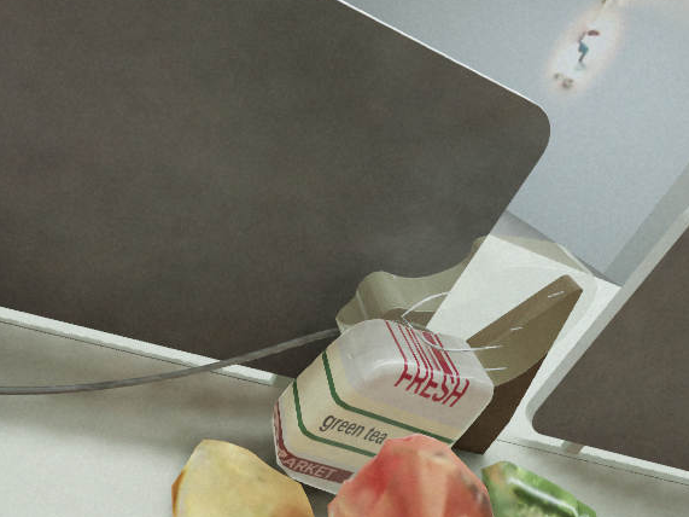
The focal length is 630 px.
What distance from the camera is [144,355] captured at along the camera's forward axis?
55.4 cm

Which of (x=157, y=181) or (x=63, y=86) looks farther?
(x=157, y=181)

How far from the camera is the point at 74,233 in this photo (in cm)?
47.3

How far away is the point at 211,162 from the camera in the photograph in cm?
46.9

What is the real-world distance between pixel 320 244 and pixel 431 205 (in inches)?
3.90

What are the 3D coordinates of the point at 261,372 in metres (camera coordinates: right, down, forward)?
(-0.082, 0.112, 0.617)

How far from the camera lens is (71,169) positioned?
447mm

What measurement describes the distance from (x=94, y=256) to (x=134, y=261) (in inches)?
1.19

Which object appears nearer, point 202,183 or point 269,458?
point 202,183

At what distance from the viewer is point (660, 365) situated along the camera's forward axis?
0.73 metres

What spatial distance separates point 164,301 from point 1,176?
15.7 centimetres

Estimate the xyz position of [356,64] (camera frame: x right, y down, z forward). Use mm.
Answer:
(8, -140, 456)

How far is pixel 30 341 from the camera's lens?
1.644 ft

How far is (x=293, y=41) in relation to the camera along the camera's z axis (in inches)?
17.21

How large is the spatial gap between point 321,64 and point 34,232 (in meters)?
0.25

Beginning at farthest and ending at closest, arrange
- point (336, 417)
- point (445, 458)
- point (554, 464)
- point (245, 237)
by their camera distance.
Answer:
point (554, 464)
point (245, 237)
point (336, 417)
point (445, 458)

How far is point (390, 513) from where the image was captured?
1.229 feet
